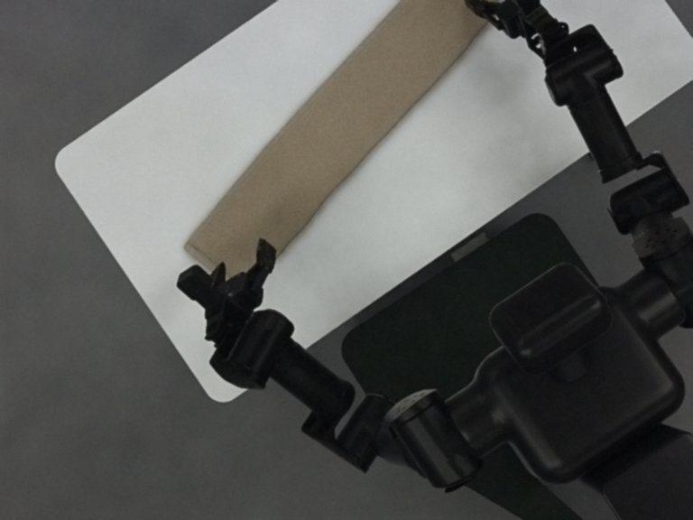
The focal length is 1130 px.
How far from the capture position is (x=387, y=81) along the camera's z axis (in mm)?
2246

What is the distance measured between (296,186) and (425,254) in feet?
0.945

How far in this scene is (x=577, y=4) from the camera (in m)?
2.257

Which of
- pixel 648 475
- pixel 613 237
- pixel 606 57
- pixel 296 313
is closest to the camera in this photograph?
pixel 648 475

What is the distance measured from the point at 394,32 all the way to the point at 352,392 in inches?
29.34

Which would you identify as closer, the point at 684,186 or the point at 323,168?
the point at 323,168

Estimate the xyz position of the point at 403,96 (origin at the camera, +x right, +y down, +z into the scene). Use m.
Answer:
(0.114, -0.325, 2.240)

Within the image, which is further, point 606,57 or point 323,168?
point 323,168

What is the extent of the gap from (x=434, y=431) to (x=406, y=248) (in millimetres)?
639

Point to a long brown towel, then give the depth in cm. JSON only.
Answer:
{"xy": [318, 134], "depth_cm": 224.3}

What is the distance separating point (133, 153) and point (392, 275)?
571mm

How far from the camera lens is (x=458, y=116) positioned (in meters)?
2.248

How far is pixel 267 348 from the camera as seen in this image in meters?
1.856

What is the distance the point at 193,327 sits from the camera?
2231 millimetres

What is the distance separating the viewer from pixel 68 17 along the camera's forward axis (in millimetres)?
3093

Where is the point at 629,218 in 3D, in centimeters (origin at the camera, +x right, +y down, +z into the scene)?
(48.8, -7.2, 194.9)

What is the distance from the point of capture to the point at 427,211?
2.237 m

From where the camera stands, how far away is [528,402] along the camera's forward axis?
5.345ft
